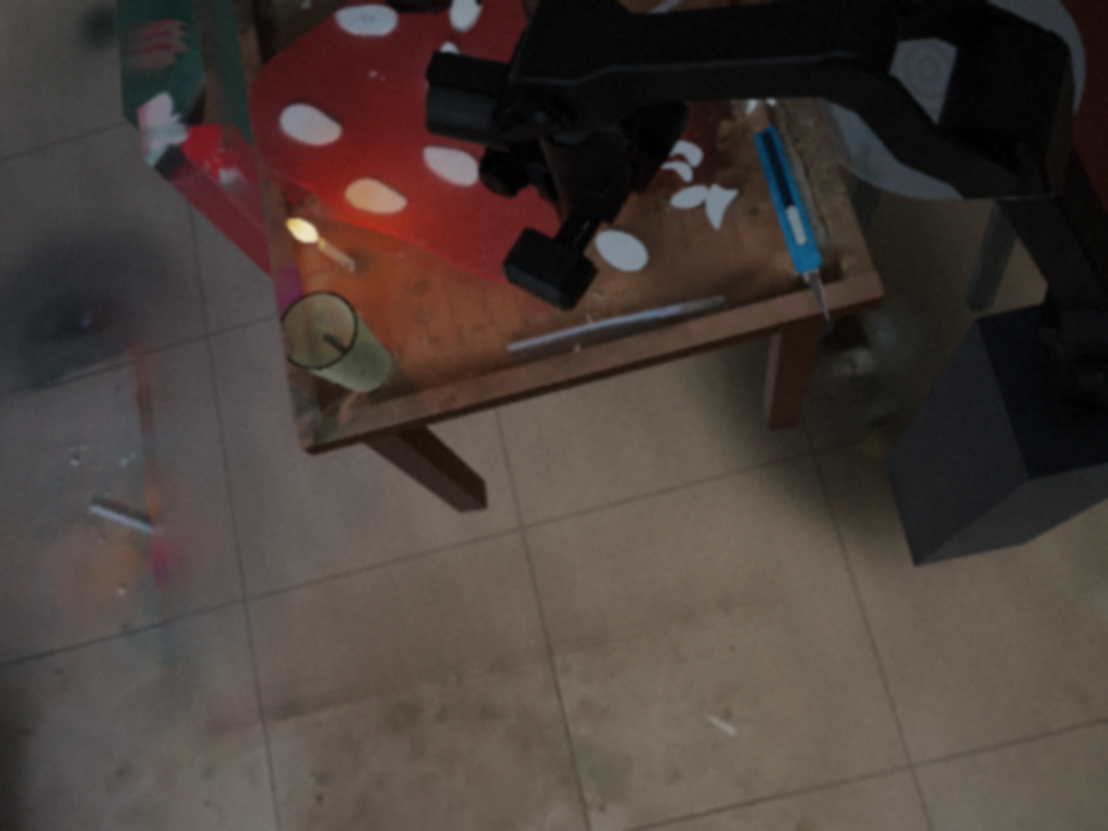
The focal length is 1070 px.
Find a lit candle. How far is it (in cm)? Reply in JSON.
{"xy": [306, 234], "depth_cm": 89.7}
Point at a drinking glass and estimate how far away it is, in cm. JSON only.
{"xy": [360, 343], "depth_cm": 85.4}
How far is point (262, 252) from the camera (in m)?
1.375
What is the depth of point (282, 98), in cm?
101.5
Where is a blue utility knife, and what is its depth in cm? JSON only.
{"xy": [795, 223], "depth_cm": 91.2}
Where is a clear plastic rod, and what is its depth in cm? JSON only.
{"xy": [581, 332], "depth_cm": 92.3}
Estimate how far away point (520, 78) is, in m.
0.626
